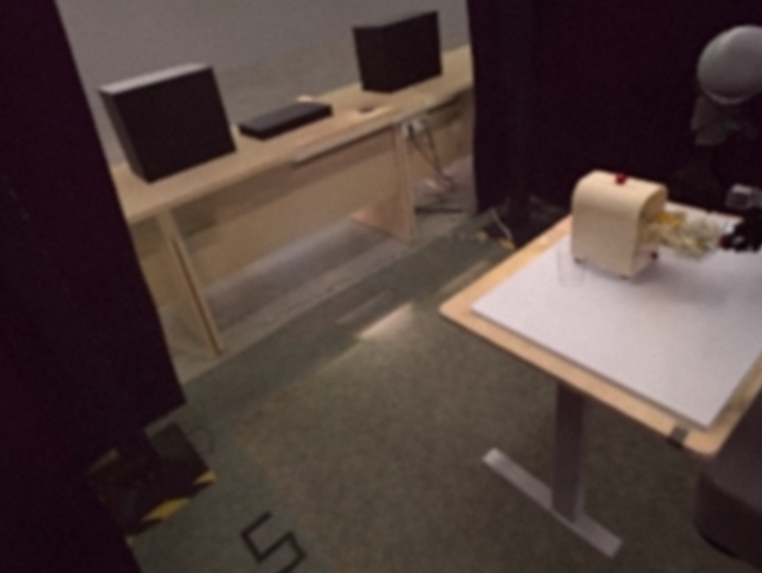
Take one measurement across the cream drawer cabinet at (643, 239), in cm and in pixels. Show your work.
Physical size ≈ 20.3 cm
Endpoints: (634, 274), (658, 185)
Size in the image = √((658 − 634)² + (274 − 185)²) = 92 px
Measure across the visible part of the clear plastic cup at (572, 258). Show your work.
Physical size ≈ 10.9 cm
Endpoints: (572, 240), (572, 287)
Size in the image = 287 − 240 = 47 px
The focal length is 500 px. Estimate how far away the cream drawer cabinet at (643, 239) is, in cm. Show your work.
Depth = focal length × physical size / size in the image = 500 × 20.3 / 92 = 110.3 cm
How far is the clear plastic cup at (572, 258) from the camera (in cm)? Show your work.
Depth = focal length × physical size / size in the image = 500 × 10.9 / 47 = 116.0 cm
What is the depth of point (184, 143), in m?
2.12
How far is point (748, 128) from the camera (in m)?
1.00
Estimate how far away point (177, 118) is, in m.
2.07
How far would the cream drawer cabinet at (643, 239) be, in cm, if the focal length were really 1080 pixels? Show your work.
Depth = focal length × physical size / size in the image = 1080 × 20.3 / 92 = 238.3 cm
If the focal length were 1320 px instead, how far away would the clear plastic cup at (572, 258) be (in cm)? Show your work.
Depth = focal length × physical size / size in the image = 1320 × 10.9 / 47 = 306.1 cm
